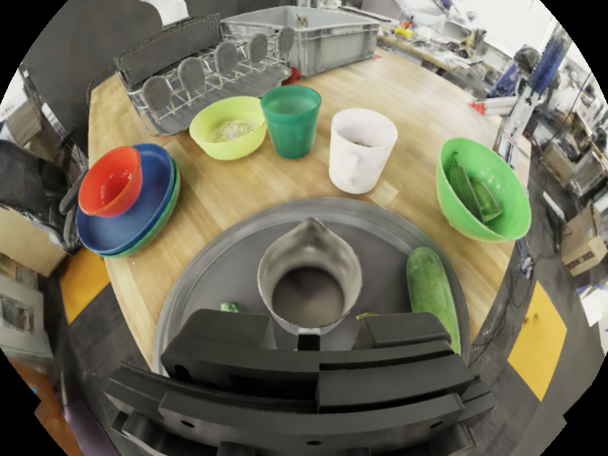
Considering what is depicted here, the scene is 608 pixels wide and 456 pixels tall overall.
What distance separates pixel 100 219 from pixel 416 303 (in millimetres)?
422

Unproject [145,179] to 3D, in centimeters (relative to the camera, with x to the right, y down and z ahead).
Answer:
(-23.7, -7.3, 27.4)

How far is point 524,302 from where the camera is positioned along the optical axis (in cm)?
86.7

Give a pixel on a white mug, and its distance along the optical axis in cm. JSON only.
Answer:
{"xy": [351, 169], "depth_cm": 20.2}

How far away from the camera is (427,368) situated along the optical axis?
32mm

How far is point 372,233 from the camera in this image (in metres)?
0.250

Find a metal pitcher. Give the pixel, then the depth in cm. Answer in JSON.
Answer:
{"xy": [309, 284], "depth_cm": 22.2}

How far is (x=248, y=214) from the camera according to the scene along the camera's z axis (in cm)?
26.6

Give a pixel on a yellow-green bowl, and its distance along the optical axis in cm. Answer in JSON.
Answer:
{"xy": [234, 112], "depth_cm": 32.9}

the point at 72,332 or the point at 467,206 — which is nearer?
the point at 467,206

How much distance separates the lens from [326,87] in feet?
1.332

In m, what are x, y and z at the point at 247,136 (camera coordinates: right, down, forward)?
(-0.072, -0.116, 0.265)

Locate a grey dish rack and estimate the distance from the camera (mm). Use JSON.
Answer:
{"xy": [253, 40], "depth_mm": 271}

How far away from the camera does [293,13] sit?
540 mm

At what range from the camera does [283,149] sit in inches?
11.21

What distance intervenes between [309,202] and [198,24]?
23.01 inches

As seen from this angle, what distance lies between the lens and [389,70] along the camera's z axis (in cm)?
47.0

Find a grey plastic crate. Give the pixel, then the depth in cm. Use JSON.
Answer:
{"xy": [317, 42], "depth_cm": 36.5}

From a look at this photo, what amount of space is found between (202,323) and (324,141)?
1.062ft

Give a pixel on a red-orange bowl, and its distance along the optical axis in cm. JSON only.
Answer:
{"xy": [107, 191], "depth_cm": 24.8}

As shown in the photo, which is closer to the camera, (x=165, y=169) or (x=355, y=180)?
(x=355, y=180)

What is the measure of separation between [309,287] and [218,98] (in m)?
0.372

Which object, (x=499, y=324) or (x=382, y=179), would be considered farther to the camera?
(x=499, y=324)
